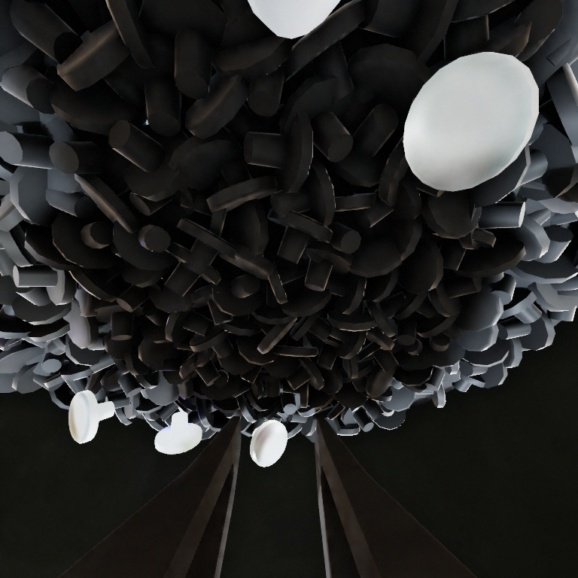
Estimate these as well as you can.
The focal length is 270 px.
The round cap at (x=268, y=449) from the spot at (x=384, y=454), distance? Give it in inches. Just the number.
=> 2.1
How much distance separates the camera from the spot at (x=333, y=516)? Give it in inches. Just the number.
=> 3.1
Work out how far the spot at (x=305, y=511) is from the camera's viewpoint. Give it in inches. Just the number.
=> 4.3
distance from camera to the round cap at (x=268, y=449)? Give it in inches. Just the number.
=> 3.8
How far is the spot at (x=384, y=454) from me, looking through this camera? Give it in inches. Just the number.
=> 4.5
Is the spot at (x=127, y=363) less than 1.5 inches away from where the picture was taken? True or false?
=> False.
